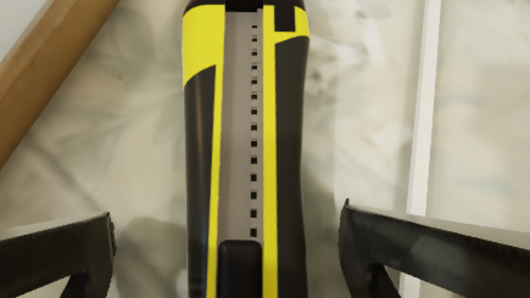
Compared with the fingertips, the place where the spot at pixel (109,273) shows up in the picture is lower.
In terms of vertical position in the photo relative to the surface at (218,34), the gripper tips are further down.
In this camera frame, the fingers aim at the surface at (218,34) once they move up.
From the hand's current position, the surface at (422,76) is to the right.
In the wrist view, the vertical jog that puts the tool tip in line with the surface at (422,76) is 3.7 cm up.
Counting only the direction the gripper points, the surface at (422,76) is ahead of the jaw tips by 3.0 cm.
